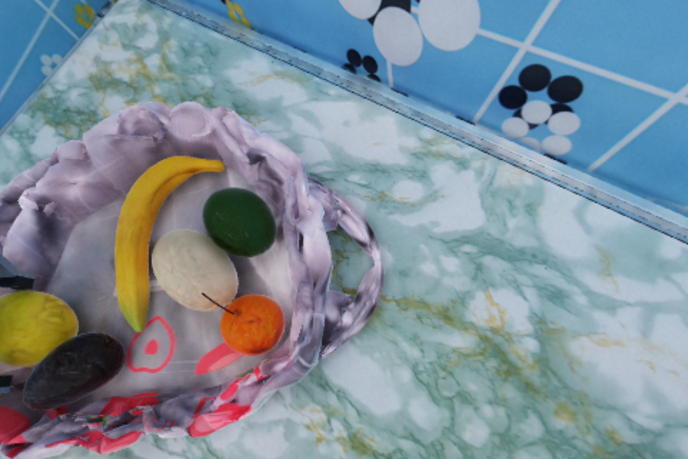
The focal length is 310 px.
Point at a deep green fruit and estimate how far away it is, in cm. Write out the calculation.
Pixel: (228, 220)
Opposite edges: (203, 222), (276, 222)
Size in pixels = 276 - 203 = 73 px
Real size ≈ 6.2 cm
Depth = focal length * real size / size in pixels = 310 * 6.2 / 73 = 26.3 cm
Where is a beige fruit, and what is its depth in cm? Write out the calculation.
Pixel: (212, 269)
Opposite edges: (169, 295), (218, 246)
Size in pixels = sqrt((218 - 169)^2 + (295 - 246)^2) = 69 px
Real size ≈ 5.9 cm
Depth = focal length * real size / size in pixels = 310 * 5.9 / 69 = 26.5 cm
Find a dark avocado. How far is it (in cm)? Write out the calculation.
Pixel: (53, 379)
Opposite edges: (57, 346), (85, 395)
Size in pixels = sqrt((85 - 57)^2 + (395 - 346)^2) = 56 px
Real size ≈ 5.1 cm
Depth = focal length * real size / size in pixels = 310 * 5.1 / 56 = 28.2 cm
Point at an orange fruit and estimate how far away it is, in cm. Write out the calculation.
Pixel: (258, 321)
Opposite edges: (242, 354), (243, 296)
Size in pixels = sqrt((243 - 242)^2 + (354 - 296)^2) = 58 px
Real size ≈ 4.7 cm
Depth = focal length * real size / size in pixels = 310 * 4.7 / 58 = 25.1 cm
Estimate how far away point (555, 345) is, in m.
0.25
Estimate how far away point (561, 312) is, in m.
0.26
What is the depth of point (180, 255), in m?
0.25
